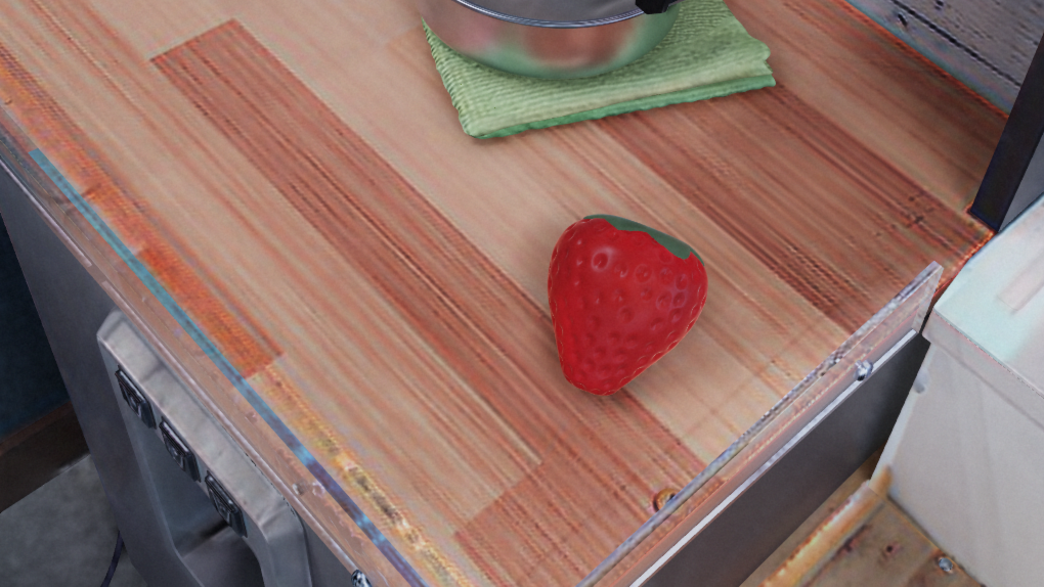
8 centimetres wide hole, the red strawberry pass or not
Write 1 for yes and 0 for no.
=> 1
